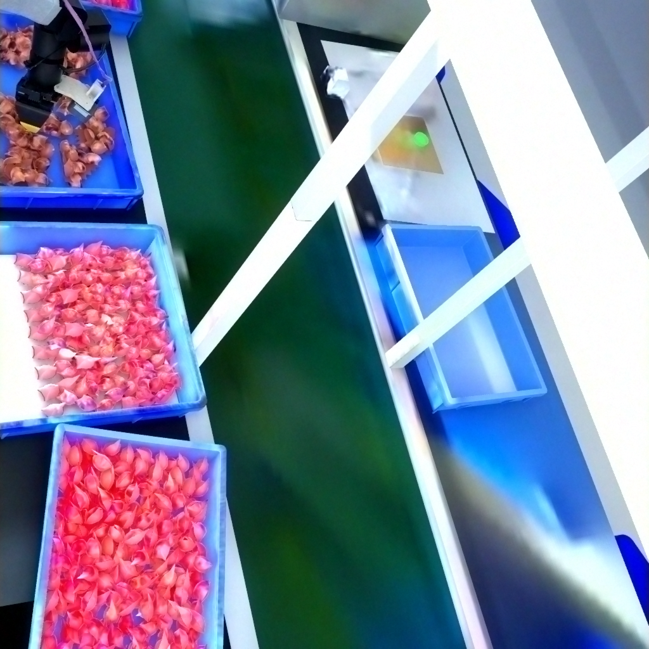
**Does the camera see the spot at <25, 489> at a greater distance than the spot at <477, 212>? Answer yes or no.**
No

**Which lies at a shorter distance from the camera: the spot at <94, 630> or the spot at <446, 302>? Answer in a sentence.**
From the camera's viewpoint, the closer of the spot at <94, 630> and the spot at <446, 302> is the spot at <94, 630>.

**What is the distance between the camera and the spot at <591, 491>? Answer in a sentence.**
The spot at <591, 491> has a depth from the camera of 1.9 metres.

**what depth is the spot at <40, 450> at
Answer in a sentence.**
In this image, the depth of the spot at <40, 450> is roughly 1.4 metres.

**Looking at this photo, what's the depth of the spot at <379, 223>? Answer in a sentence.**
Looking through the camera, the spot at <379, 223> is about 2.0 metres away.

